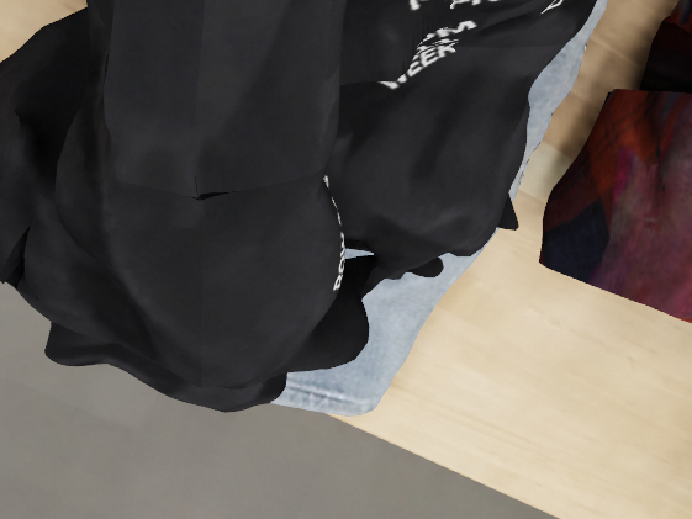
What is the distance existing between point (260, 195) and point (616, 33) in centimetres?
25.7

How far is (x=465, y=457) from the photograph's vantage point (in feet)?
1.948

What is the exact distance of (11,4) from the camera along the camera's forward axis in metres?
0.425

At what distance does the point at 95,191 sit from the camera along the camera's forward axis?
0.808ft

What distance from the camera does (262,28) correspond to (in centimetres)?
20.6

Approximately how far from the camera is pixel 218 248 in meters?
0.245

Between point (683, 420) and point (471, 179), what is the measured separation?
1.033 ft

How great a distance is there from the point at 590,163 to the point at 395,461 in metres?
1.641

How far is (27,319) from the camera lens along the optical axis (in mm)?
1785

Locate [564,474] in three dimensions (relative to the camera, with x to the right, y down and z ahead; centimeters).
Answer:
(12.8, 12.6, 60.3)

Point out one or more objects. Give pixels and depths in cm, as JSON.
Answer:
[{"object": "black hoodie", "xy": [160, 117], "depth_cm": 21.6}]

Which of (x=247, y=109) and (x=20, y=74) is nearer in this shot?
(x=247, y=109)

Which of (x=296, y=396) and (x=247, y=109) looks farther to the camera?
(x=296, y=396)

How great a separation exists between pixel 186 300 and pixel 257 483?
182.9cm

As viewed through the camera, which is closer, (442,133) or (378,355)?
(442,133)

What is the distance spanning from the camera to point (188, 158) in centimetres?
22.2

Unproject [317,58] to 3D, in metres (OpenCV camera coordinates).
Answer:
(-0.006, -0.044, 0.218)

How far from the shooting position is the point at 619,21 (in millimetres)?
435
